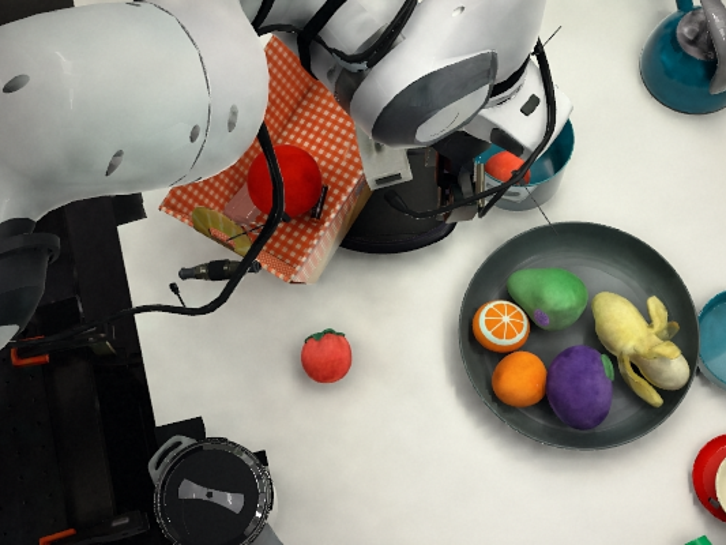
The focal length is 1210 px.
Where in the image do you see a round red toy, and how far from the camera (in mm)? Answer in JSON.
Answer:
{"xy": [324, 365], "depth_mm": 1251}

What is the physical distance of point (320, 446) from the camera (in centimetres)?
126.5

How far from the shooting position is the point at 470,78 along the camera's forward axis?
882 mm

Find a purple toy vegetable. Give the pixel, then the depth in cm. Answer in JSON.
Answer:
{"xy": [582, 403], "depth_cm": 120.5}

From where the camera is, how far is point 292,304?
1.323 m

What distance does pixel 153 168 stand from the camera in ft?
2.197

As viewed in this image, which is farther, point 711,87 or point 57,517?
point 711,87

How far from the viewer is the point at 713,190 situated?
1.343 meters

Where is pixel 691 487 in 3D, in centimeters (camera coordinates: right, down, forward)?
(33.5, 21.9, 123.0)

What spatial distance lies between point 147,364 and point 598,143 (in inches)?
22.08

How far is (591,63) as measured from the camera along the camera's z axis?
4.618 ft

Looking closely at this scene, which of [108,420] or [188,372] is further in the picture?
[108,420]

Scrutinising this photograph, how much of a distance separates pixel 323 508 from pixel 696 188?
542mm

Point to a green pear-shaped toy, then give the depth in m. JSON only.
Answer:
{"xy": [550, 307], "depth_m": 1.243}

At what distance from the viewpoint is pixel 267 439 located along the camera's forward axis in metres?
1.271

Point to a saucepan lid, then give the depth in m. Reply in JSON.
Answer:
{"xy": [232, 484], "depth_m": 1.159}

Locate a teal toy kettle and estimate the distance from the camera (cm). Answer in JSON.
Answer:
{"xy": [699, 91], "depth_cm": 134.1}

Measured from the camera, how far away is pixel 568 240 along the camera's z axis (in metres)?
1.316

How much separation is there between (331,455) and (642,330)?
0.345 meters

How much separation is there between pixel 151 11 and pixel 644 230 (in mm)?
788

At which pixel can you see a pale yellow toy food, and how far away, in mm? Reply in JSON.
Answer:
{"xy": [655, 363], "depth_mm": 1216}

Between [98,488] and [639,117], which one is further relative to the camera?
[639,117]

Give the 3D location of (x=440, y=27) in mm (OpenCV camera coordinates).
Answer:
(55, -175, 863)
